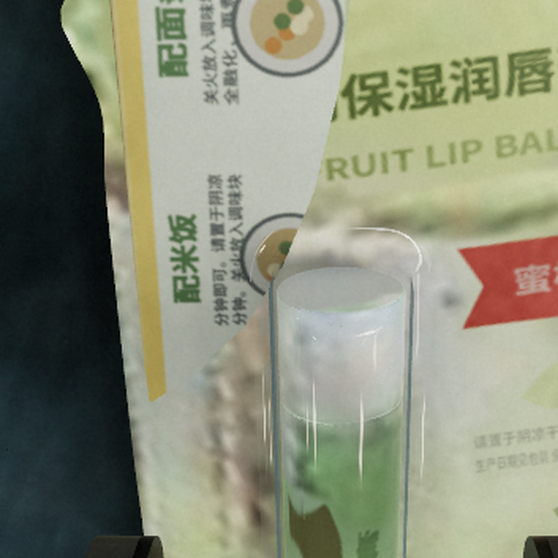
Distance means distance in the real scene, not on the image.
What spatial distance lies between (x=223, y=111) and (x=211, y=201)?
0.011 m

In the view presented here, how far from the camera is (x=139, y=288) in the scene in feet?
0.431

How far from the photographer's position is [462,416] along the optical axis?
0.444 ft

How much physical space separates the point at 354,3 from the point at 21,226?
0.210 feet

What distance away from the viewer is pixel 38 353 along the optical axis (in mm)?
160

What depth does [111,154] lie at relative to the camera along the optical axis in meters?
0.126

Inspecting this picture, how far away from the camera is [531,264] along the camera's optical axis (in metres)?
0.127

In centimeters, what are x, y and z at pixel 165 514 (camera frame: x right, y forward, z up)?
(-1.7, 14.4, -3.4)

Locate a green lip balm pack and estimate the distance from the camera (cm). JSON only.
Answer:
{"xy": [438, 226], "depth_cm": 12.6}

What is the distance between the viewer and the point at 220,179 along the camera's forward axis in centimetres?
12.6

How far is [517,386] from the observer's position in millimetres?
133

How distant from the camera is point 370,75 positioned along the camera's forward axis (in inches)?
4.73

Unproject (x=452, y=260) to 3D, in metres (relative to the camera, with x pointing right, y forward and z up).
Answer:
(0.023, 0.127, 0.002)
